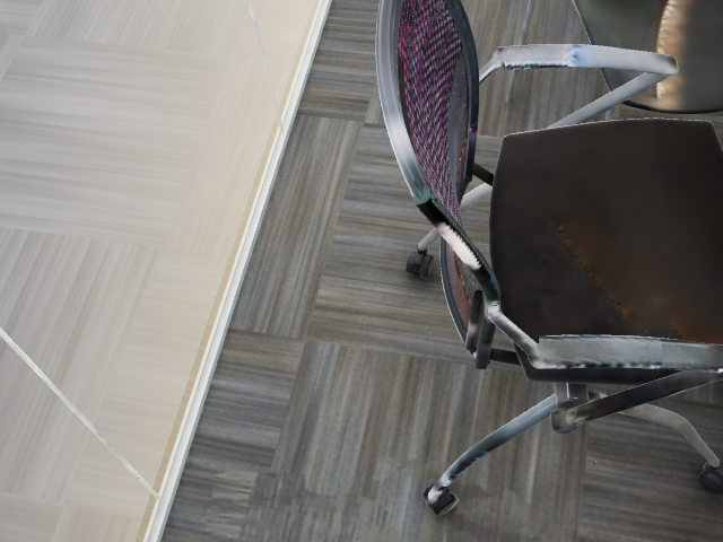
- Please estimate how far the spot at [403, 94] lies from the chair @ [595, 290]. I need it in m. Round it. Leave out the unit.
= 0.5
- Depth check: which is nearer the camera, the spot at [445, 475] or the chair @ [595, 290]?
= chair @ [595, 290]
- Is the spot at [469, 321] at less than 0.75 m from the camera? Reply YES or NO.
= NO
